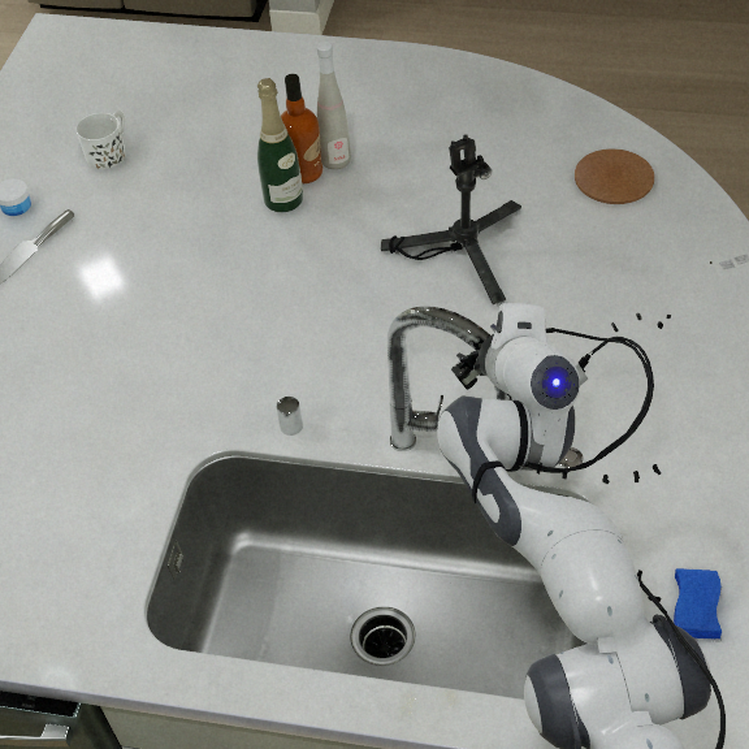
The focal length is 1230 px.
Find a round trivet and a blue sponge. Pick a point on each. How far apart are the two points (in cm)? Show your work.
Round trivet: at (600, 182), depth ~ 265.6 cm
Blue sponge: at (705, 620), depth ~ 196.2 cm
Gap across the image ~ 81.1 cm
Depth gap = 265.6 - 196.2 = 69.4 cm
Total distance = sqrt(gap across the image**2 + depth gap**2) = sqrt(81.1**2 + 69.4**2) = 106.7 cm
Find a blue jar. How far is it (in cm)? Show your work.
Pixel: (17, 193)
Edges: (5, 180), (22, 213)
Apparent size = sqrt((22 - 5)**2 + (213 - 180)**2) = 37 px
Actual size ~ 8.3 cm
Distance from the camera = focal length * actual size / apparent size = 1230 * 8.3 / 37 = 275.9 cm
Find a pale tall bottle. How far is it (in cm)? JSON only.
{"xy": [338, 138], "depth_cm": 266.9}
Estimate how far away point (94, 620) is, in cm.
204.1
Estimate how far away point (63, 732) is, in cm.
201.1
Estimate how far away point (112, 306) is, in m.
2.502
